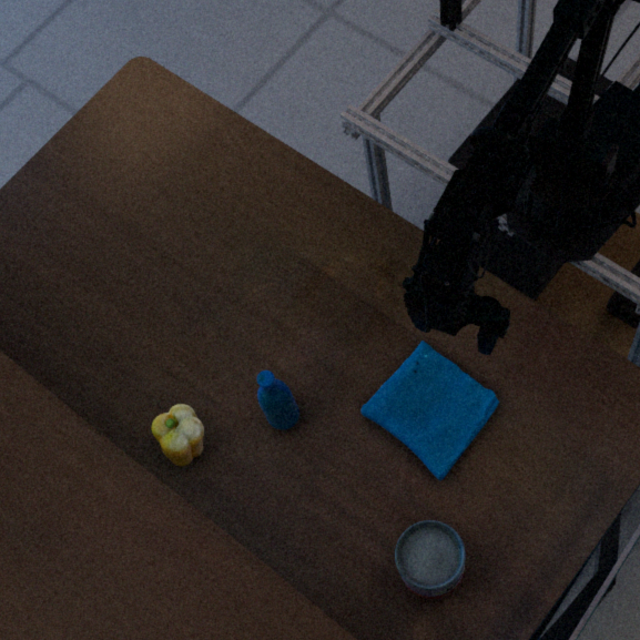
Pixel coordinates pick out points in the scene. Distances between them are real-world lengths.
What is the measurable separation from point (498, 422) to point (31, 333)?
529 millimetres

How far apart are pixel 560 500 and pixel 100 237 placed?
1.972 feet

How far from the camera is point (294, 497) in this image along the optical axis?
1.086 m

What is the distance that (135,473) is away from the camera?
98.3 cm

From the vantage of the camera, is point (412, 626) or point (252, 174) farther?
point (252, 174)

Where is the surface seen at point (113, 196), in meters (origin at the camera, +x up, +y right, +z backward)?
(0.145, -0.243, -1.272)

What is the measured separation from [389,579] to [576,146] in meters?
0.476

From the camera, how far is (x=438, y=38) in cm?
138.2

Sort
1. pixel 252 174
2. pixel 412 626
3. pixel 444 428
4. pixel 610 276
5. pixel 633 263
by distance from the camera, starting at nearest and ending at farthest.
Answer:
pixel 412 626
pixel 444 428
pixel 610 276
pixel 252 174
pixel 633 263

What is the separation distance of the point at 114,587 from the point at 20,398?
0.698 feet

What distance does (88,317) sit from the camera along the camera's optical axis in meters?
1.207

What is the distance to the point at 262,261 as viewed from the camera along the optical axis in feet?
3.966

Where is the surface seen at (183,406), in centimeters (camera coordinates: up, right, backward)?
(-8.9, -14.0, -110.0)

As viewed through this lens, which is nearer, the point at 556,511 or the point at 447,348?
the point at 556,511

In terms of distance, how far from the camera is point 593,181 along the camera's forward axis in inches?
44.09

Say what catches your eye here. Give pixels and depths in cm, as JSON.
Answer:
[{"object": "can", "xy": [438, 572], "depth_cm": 98.6}, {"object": "yellow bell pepper", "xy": [179, 433], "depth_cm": 108.4}, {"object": "folded blue cloth", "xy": [416, 400], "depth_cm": 110.0}, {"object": "blue bottle", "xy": [268, 390], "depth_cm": 104.1}]

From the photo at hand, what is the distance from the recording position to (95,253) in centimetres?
124.2

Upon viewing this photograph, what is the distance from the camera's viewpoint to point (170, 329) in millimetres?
1187
